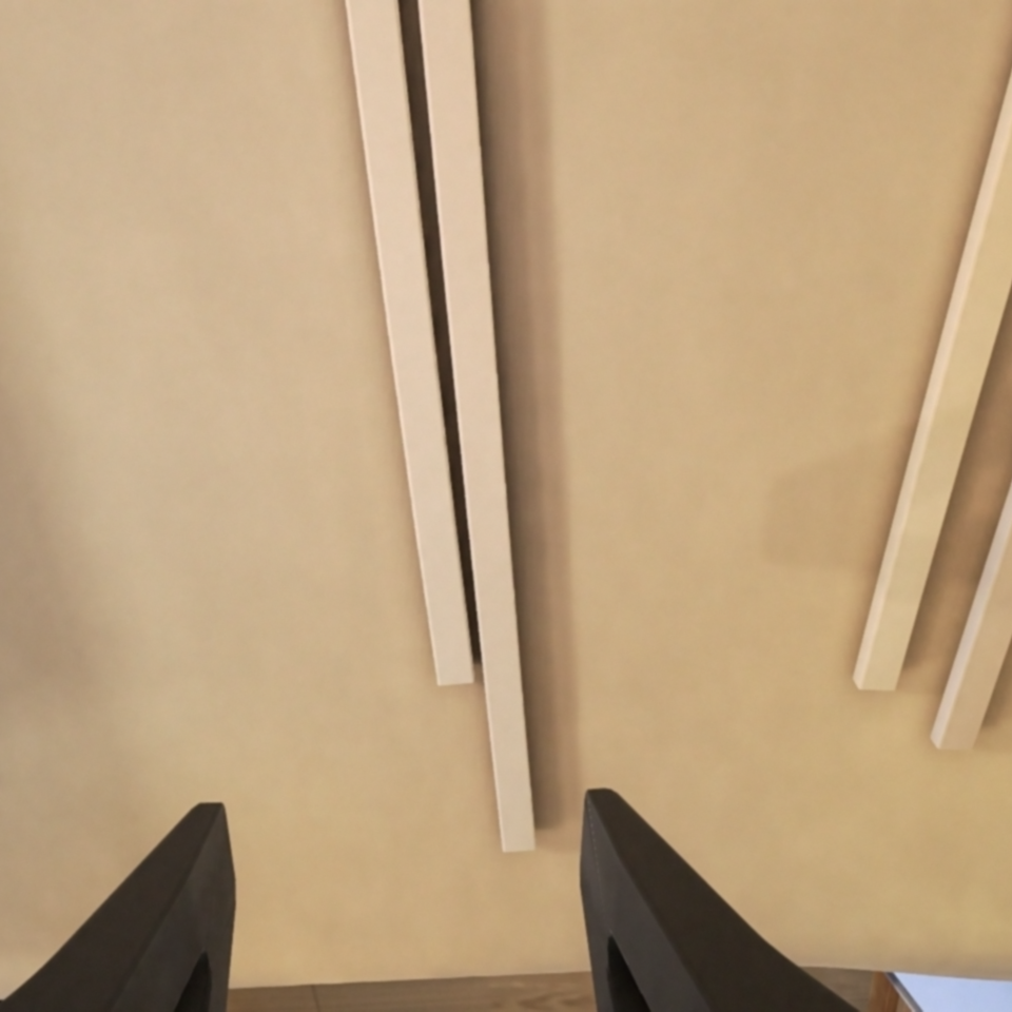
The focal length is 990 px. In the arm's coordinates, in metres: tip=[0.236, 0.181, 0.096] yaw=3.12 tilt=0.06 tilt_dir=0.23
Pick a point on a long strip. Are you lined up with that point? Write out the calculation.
Long strip: at (442, 53)
Where the gripper would land: (421, 586)
Error right in the picture ≈ 0.004 m
Error up in the picture ≈ 0.077 m
Picture right, in the arm's axes = (cos(yaw), sin(yaw)) = (cos(3.12), sin(3.12)) = (-1.000, 0.022)
Picture up, in the arm's axes = (-sin(yaw), cos(yaw)) = (-0.022, -1.000)
Move = error right × picture right + error up × picture up = 0.004 × (-1.000, 0.022) + 0.077 × (-0.022, -1.000) = (-0.006, -0.077) m
Target = tip + move = (0.236, 0.181) + (-0.006, -0.077) = (0.230, 0.104) m
Distance to move = √((-0.006)² + (-0.077)²) = 0.077 m
Lined up (within 0.02 m)? 0.077 ≥ 0.02, so no
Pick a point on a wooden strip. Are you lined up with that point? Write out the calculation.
Wooden strip: at (990, 631)
Where the gripper would land: (421, 586)
Error right in the picture ≈ 0.087 m
Error up in the picture ≈ -0.005 m
Picture right, in the arm's axes = (cos(yaw), sin(yaw)) = (cos(3.12), sin(3.12)) = (-1.000, 0.022)
Picture up, in the arm's axes = (-sin(yaw), cos(yaw)) = (-0.022, -1.000)
Move = error right × picture right + error up × picture up = 0.087 × (-1.000, 0.022) + (-0.005) × (-0.022, -1.000) = (-0.087, 0.007) m
Target = tip + move = (0.236, 0.181) + (-0.087, 0.007) = (0.149, 0.188) m
Distance to move = √((-0.087)² + 0.007²) = 0.087 m
Lined up (within 0.02 m)? 0.087 ≥ 0.02, so no
